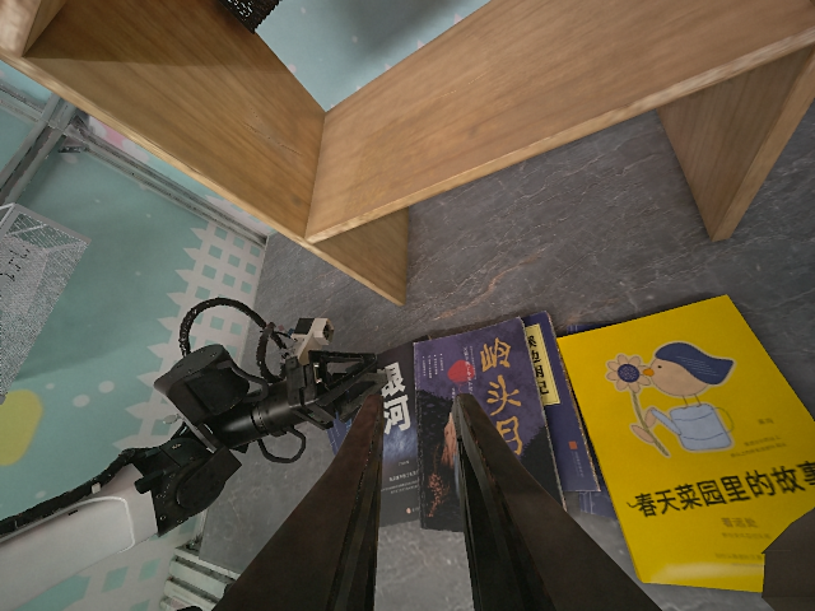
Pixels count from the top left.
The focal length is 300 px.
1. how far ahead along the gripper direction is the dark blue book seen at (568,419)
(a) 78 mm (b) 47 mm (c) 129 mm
c
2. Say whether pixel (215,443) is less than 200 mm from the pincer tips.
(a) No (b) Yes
a
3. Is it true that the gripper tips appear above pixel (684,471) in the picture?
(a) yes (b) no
a
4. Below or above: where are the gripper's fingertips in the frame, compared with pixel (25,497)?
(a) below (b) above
b
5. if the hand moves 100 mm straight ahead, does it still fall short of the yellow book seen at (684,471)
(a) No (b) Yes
a
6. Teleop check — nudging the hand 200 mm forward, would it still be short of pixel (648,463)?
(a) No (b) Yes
a
